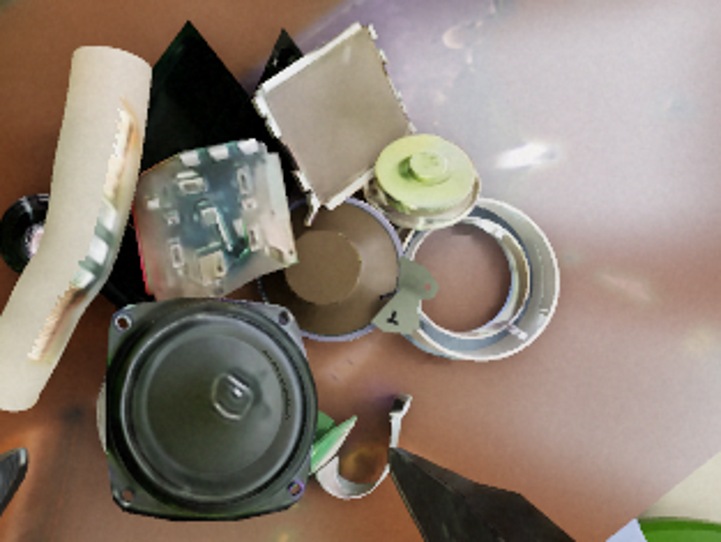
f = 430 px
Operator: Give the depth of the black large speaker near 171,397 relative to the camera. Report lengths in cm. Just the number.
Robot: 15.7
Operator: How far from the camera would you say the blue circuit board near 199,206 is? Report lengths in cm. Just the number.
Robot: 17.0
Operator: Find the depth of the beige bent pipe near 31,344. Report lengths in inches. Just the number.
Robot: 5.3
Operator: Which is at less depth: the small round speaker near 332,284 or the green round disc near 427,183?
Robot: small round speaker
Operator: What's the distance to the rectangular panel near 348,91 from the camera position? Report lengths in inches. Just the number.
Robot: 8.1
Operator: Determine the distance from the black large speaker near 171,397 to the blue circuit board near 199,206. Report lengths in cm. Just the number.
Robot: 7.8
